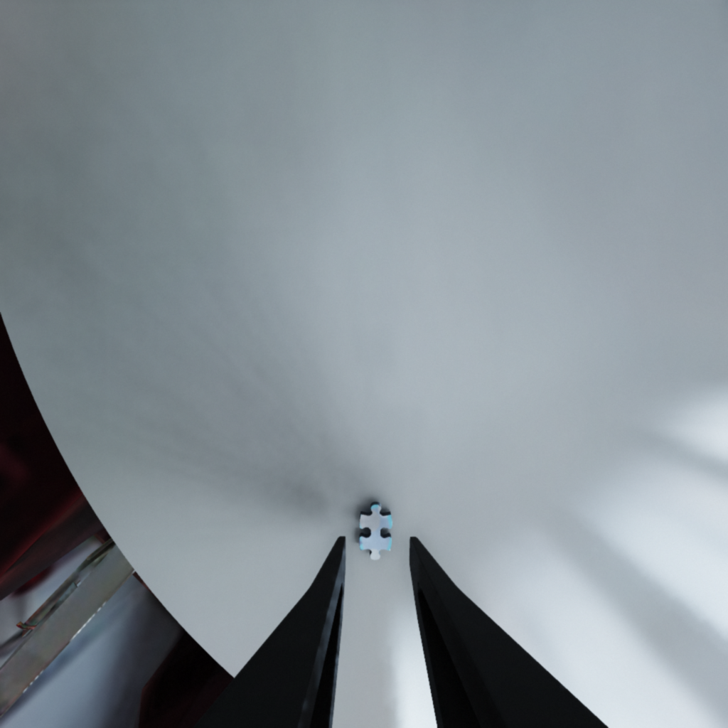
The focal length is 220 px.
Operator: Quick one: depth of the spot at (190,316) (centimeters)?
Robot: 10.1 cm.
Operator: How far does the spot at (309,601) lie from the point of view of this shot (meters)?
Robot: 0.062 m.
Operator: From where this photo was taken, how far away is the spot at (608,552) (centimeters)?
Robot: 11.2 cm.
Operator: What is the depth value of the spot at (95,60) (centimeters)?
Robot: 9.1 cm.
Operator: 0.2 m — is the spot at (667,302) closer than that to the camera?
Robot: Yes.
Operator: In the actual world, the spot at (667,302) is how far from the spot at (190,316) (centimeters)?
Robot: 21.8 cm.
